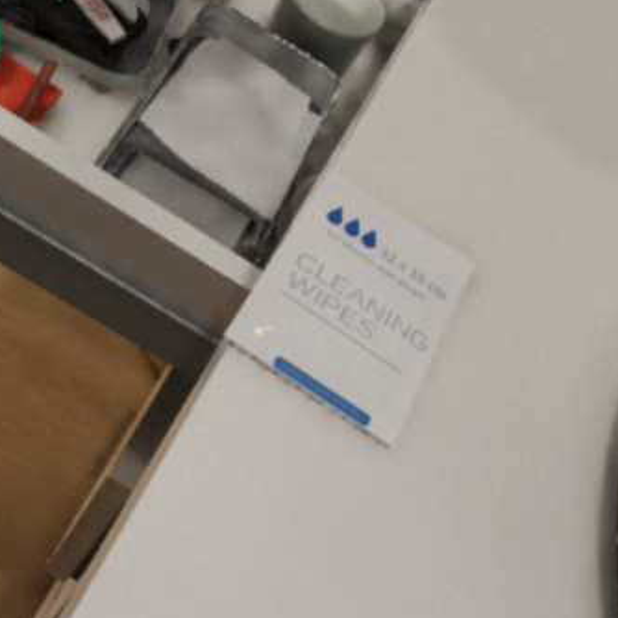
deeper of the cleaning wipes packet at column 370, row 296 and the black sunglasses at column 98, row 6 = The black sunglasses.
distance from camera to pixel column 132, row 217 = 0.382 m.
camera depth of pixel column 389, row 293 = 0.298 m.
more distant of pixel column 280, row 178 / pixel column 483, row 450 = Pixel column 280, row 178.
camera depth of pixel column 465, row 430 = 0.287 m.
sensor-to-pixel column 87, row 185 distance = 0.380 m.
